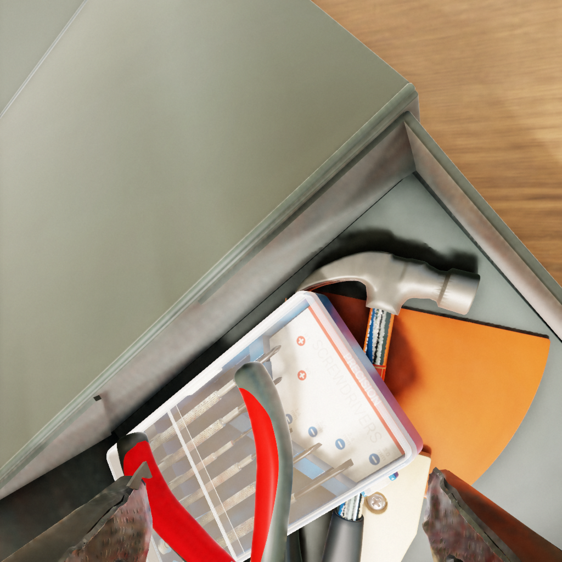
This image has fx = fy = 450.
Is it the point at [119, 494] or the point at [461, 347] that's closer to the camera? point at [119, 494]
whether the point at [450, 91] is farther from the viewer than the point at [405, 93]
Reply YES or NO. YES
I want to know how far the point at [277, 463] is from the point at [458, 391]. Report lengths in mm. 75
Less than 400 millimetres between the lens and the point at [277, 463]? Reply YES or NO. YES
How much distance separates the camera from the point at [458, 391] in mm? 174
